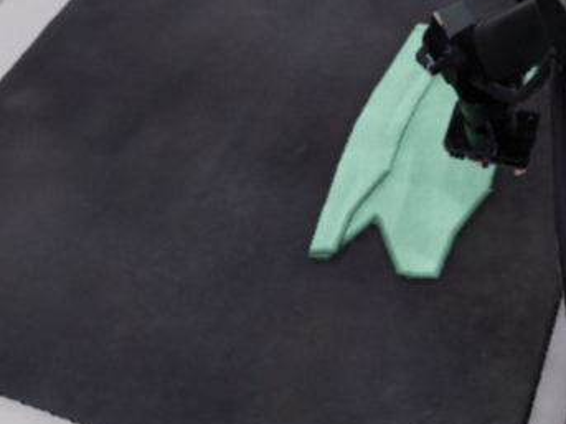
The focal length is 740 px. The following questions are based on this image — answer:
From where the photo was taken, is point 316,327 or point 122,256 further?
point 122,256

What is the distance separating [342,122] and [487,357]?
0.425 meters

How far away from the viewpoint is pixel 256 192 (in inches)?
41.07

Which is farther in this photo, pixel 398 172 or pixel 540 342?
pixel 398 172

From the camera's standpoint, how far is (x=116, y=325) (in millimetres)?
957

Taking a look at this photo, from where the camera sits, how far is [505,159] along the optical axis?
832 mm

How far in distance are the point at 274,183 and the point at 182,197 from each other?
0.444 feet

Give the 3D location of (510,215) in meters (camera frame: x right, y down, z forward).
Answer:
(0.291, 0.004, 0.927)

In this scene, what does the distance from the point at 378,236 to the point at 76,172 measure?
48.6 cm

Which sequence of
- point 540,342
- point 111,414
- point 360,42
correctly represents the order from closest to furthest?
point 540,342
point 111,414
point 360,42

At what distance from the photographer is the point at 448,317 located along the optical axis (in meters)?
0.860

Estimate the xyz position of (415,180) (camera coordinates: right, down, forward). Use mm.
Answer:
(178, -42, 988)

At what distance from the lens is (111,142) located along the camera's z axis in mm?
1169

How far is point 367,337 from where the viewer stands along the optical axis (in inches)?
34.17

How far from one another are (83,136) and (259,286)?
1.425 ft

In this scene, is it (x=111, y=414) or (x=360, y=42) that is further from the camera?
(x=360, y=42)

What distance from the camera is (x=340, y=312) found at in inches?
35.28

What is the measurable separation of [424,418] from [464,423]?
4.3cm

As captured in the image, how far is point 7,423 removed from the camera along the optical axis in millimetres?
920

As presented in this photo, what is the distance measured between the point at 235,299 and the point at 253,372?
4.20 inches

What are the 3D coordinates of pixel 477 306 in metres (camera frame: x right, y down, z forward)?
(0.231, 0.111, 0.860)

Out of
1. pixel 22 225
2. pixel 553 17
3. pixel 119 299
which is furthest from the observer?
pixel 22 225

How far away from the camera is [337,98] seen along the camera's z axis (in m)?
1.123
